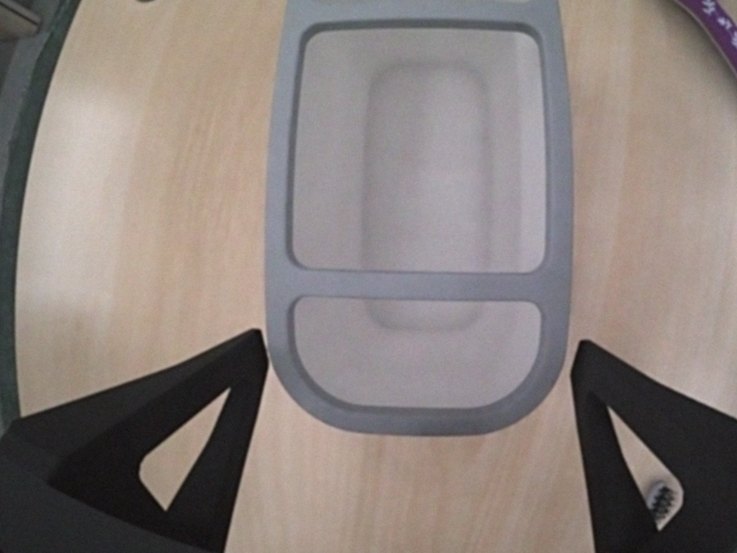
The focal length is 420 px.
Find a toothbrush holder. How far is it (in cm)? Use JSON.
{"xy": [407, 216], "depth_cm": 21.3}
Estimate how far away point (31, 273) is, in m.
0.223
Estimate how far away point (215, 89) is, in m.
0.221
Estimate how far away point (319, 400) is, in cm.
10.1
